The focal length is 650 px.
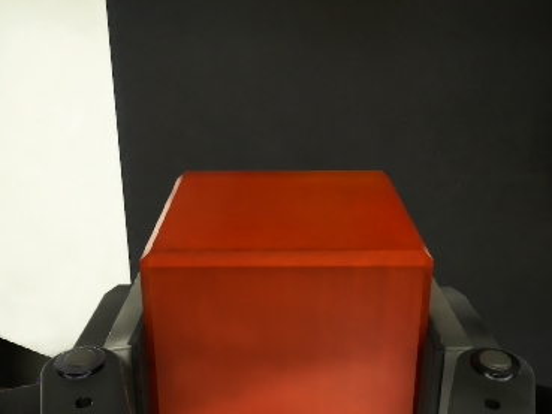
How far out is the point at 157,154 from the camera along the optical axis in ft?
0.884

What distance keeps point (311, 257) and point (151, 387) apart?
0.127 ft

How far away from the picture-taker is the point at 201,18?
0.829 ft

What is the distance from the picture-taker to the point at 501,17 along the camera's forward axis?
25.1 centimetres

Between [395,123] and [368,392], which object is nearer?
[368,392]

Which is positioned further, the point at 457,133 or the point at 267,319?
the point at 457,133

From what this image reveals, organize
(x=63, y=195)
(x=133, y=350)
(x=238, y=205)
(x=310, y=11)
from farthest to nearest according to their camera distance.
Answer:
(x=63, y=195), (x=310, y=11), (x=238, y=205), (x=133, y=350)

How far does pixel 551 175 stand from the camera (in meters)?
0.270

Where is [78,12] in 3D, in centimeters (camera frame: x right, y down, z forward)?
(-7.7, -7.6, 25.5)

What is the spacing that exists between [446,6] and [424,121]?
1.77 inches

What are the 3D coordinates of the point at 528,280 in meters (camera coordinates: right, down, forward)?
(0.111, 0.032, 0.284)

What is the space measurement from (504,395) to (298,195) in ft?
0.195

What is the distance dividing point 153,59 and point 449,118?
0.397 feet

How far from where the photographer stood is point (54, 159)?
27.3 centimetres

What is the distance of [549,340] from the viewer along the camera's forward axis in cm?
29.3

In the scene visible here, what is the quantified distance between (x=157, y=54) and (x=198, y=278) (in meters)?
0.168

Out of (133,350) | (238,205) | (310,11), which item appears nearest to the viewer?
(133,350)

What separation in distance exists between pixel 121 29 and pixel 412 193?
5.31 inches

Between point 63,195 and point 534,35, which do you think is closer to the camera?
point 534,35

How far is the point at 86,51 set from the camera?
0.259m

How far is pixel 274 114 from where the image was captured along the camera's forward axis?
26.4 cm

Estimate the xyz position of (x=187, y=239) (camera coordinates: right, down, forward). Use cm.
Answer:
(-1.5, 0.6, 11.4)

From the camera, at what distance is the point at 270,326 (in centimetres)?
11.2
